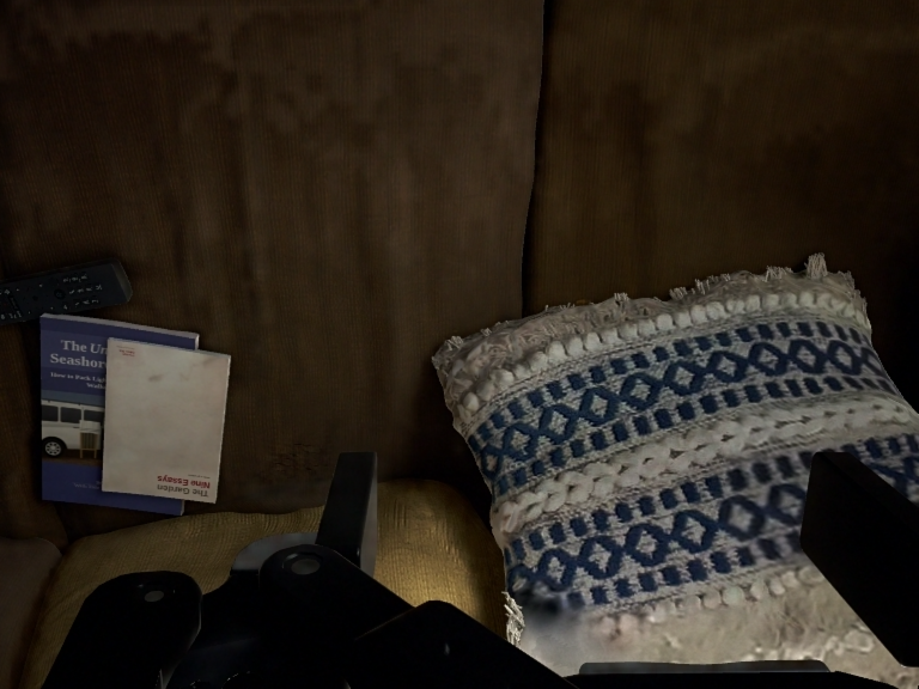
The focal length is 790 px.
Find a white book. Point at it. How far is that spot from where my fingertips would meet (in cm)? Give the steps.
Where the fingertips would meet: at (580, 469), depth: about 16.7 cm
White book: at (144, 412), depth: about 85.5 cm
Ahead = object depth - fingertip depth = 85.5 - 16.7 = 68.8 cm
Right of the fingertips: about -36.5 cm
Down from the fingertips: about 4.6 cm
Total distance = sqrt(ahead^2 + right^2 + down^2) = sqrt(68.8^2 + (-36.5)^2 + 4.6^2) = 78.0 cm
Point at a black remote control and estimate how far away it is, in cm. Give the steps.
Location: (81, 278)
Edges: (59, 268), (67, 313)
Span in the image = sqrt((67 - 59)^2 + (313 - 268)^2) = 46 px
Physical span: about 4.7 cm
Distance = focal length * physical span / span in the image = 790 * 4.7 / 46 = 80.7 cm
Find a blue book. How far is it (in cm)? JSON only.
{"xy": [81, 421], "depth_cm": 86.2}
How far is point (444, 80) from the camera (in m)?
0.757
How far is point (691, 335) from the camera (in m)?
0.786
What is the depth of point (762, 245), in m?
0.865
